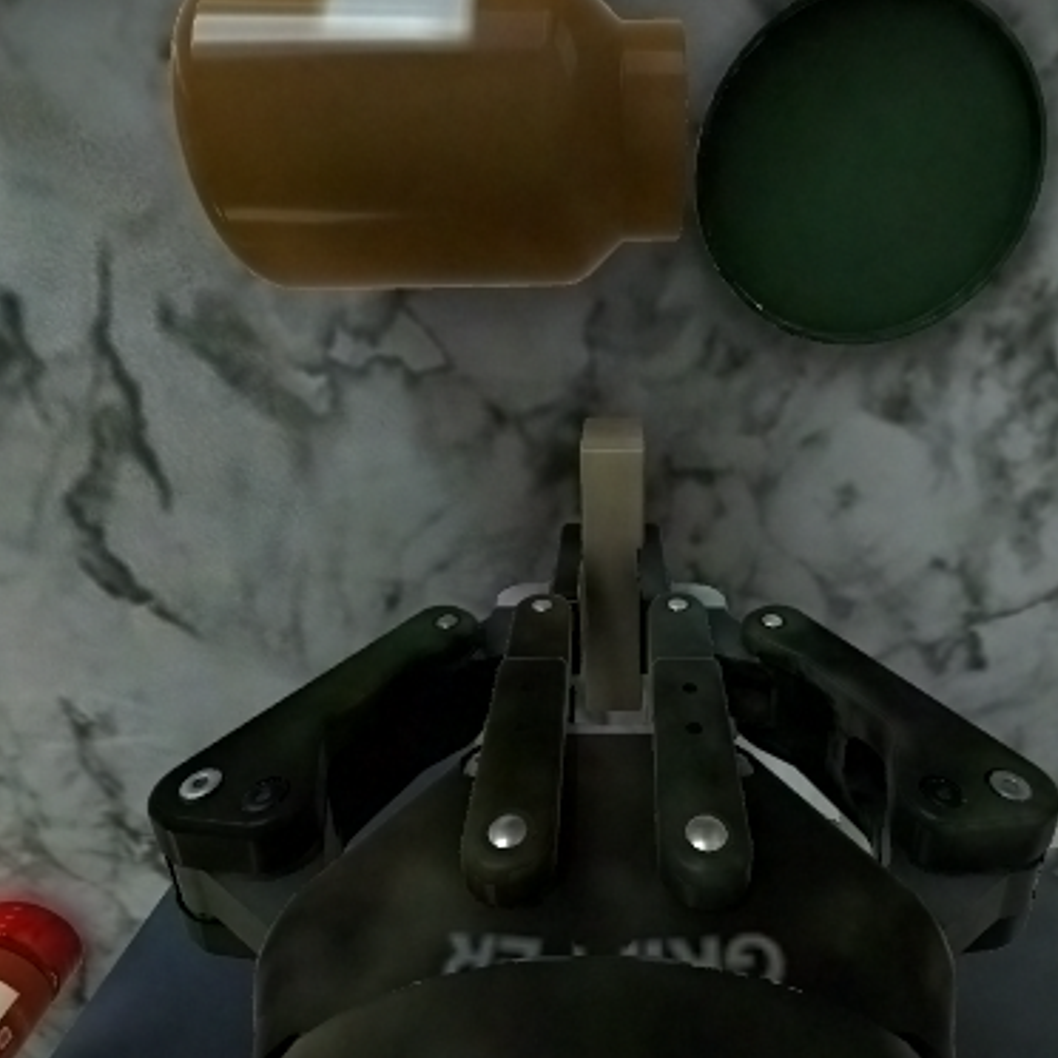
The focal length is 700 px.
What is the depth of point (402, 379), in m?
0.20
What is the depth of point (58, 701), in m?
0.24
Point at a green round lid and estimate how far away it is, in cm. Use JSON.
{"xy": [937, 146], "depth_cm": 17.7}
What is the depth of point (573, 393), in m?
0.20
